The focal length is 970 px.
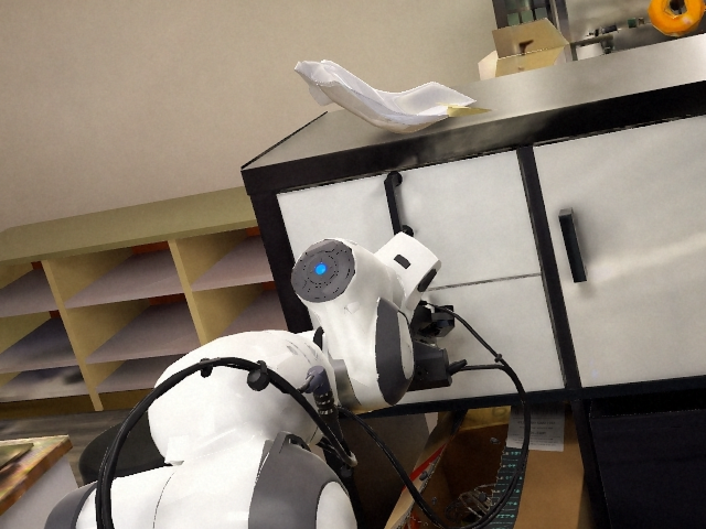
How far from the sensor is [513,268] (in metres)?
1.25

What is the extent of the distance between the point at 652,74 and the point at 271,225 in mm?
532

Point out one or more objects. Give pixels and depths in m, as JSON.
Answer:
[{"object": "translucent plastic bag", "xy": [428, 111], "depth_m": 1.278}]

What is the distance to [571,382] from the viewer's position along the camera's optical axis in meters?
1.27

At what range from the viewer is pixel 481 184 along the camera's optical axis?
1.22 meters

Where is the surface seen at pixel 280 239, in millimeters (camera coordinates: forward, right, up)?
(1324, -99, 34)

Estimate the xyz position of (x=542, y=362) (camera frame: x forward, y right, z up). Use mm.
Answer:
(1279, 250, -129)

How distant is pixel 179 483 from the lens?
0.62 meters

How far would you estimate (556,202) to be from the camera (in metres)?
1.20

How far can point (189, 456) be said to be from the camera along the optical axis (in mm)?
651

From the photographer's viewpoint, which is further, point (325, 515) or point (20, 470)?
point (20, 470)

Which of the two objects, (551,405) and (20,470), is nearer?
(551,405)

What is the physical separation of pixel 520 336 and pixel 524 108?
298 mm

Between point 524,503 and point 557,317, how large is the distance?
0.24 meters

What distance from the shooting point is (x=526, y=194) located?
1.22 metres

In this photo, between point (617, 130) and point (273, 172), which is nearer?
point (617, 130)

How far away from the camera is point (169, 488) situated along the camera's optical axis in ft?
2.03

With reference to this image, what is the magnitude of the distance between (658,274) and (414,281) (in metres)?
0.33
